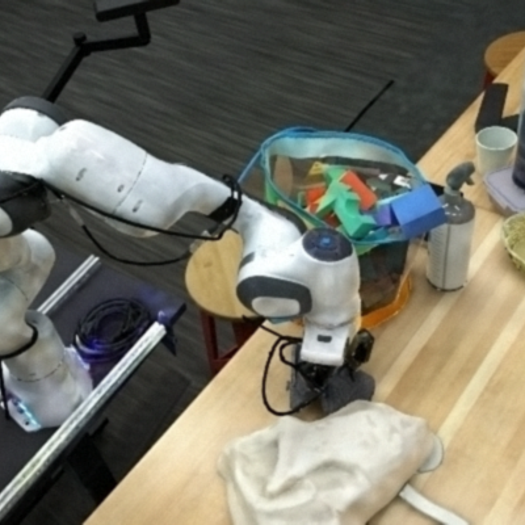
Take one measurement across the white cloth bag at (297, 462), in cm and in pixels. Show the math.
Actual size: about 36.6 cm
Edges: (218, 462), (441, 462)
Apparent size = 441 - 218 = 223 px
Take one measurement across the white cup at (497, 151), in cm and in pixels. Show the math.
Actual size: about 7.3 cm
Edges: (478, 151), (512, 151)
Apparent size = 512 - 478 = 34 px
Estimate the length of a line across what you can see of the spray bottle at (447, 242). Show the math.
Actual size: about 7.9 cm
Edges: (428, 240), (471, 246)
Apparent size = sqrt((471 - 428)^2 + (246 - 240)^2) = 43 px
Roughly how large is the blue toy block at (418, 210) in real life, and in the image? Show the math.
Actual size: about 7.4 cm
Edges: (397, 220), (439, 202)
Apparent size = sqrt((439 - 397)^2 + (220 - 202)^2) = 46 px
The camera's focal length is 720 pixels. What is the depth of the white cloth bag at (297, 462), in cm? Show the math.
Distance from the camera = focal length * actual size / apparent size = 720 * 36.6 / 223 = 118.2 cm
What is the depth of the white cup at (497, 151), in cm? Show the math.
Distance from the camera = focal length * actual size / apparent size = 720 * 7.3 / 34 = 154.6 cm
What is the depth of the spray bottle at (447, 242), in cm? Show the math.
Distance from the camera = focal length * actual size / apparent size = 720 * 7.9 / 43 = 132.3 cm
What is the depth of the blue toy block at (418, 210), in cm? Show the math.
Distance from the camera = focal length * actual size / apparent size = 720 * 7.4 / 46 = 115.8 cm
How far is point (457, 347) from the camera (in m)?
1.322
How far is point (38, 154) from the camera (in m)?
0.923
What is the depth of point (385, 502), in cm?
111.0
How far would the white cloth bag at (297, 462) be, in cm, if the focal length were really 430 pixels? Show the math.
Distance from the camera = focal length * actual size / apparent size = 430 * 36.6 / 223 = 70.6 cm
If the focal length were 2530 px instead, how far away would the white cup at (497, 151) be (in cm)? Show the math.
Distance from the camera = focal length * actual size / apparent size = 2530 * 7.3 / 34 = 543.2 cm
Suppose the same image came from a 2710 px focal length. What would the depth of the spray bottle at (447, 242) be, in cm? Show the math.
Distance from the camera = focal length * actual size / apparent size = 2710 * 7.9 / 43 = 497.9 cm
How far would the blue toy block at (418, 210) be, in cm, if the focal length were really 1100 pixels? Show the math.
Distance from the camera = focal length * actual size / apparent size = 1100 * 7.4 / 46 = 177.0 cm
